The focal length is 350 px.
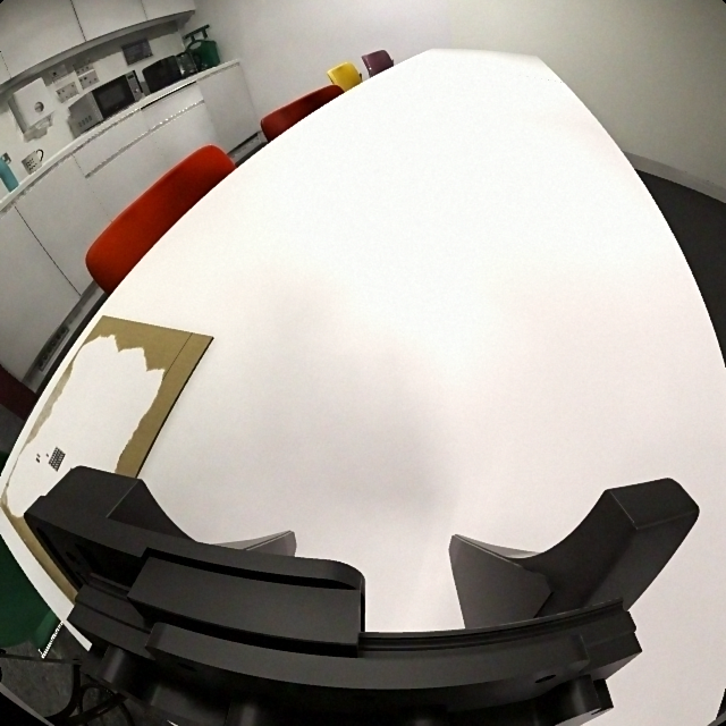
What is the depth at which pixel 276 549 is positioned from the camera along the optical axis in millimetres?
119

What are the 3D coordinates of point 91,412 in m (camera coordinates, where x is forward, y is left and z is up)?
(0.287, 0.282, -0.051)

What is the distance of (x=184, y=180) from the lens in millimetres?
656

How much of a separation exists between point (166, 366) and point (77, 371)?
15.4 centimetres

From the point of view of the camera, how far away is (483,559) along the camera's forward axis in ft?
0.328

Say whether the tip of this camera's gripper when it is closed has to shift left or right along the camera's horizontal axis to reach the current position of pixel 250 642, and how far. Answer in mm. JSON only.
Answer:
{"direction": "left", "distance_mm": 18}

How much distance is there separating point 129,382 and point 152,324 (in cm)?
7.7

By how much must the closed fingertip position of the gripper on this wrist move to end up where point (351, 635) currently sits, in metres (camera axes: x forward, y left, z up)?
(-0.117, 0.006, 0.053)

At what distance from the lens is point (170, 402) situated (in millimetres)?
279

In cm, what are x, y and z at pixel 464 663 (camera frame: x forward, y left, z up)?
(2.5, -1.0, -3.0)

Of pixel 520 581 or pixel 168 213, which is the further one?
pixel 168 213

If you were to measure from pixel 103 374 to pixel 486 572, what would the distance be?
0.395 m

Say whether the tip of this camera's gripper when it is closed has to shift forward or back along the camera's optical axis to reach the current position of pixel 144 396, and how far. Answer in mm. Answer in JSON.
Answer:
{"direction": "forward", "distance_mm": 140}

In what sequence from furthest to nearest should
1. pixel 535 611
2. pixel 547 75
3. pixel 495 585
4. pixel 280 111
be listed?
1. pixel 547 75
2. pixel 280 111
3. pixel 495 585
4. pixel 535 611

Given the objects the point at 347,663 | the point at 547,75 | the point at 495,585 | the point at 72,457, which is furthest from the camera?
the point at 547,75

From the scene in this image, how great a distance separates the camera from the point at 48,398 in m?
0.310

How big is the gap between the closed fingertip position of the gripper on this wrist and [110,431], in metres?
0.273

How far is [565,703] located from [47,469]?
1.415 feet

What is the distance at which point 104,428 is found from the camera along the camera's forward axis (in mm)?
273

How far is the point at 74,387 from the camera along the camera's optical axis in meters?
0.312

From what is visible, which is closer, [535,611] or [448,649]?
[448,649]

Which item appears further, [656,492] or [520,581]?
[520,581]

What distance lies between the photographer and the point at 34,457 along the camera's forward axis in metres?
0.263

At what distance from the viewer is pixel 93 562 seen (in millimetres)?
40

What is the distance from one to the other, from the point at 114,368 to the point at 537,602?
0.406 m

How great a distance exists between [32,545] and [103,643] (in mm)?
368

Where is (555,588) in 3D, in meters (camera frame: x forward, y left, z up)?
(0.058, -0.042, -0.049)
